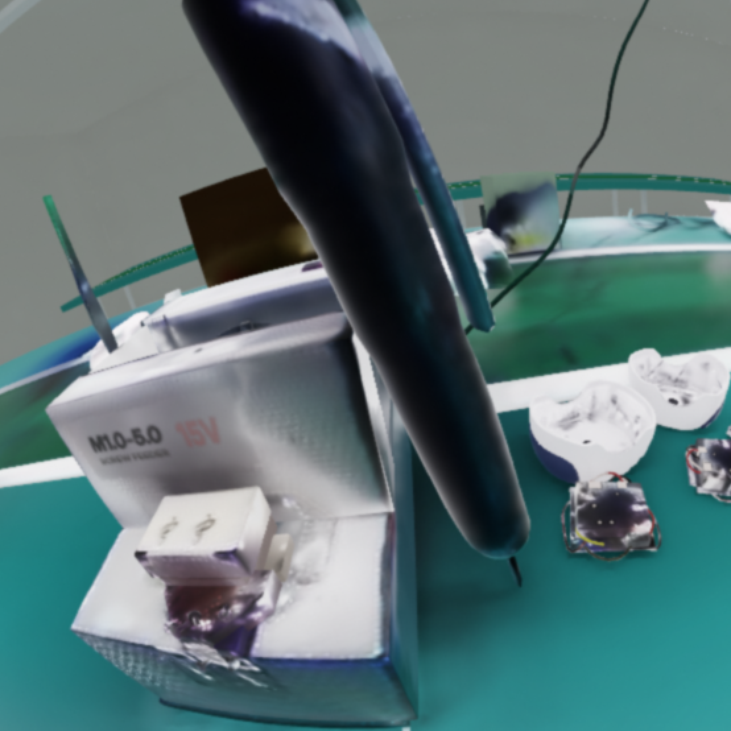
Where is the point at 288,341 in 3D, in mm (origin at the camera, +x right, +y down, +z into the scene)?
(-23, -8, 126)

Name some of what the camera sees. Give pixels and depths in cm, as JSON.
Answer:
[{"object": "screw feeder machine", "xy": [276, 564], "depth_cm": 12.7}, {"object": "dark wired component", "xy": [711, 462], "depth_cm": 20.5}, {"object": "black electric screwdriver", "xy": [392, 273], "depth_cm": 9.6}]

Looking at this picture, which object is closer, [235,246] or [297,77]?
[297,77]

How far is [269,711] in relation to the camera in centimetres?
13.2

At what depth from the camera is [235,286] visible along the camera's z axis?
22.0 cm

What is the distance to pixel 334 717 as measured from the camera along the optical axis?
128 mm

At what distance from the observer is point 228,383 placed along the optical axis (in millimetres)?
125

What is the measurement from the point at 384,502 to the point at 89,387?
12.4 centimetres

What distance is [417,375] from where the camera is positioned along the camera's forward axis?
0.355 ft

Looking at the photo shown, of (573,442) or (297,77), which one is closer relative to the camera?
(297,77)

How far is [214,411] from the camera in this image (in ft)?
0.428

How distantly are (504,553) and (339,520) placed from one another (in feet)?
0.216

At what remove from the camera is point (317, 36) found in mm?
73

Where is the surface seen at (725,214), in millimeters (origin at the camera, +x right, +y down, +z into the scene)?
(1037, -484, 859)

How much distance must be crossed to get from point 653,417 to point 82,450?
32.0 centimetres

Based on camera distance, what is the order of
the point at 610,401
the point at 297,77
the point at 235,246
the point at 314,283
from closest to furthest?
the point at 297,77 → the point at 314,283 → the point at 610,401 → the point at 235,246

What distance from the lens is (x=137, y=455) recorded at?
0.467 ft
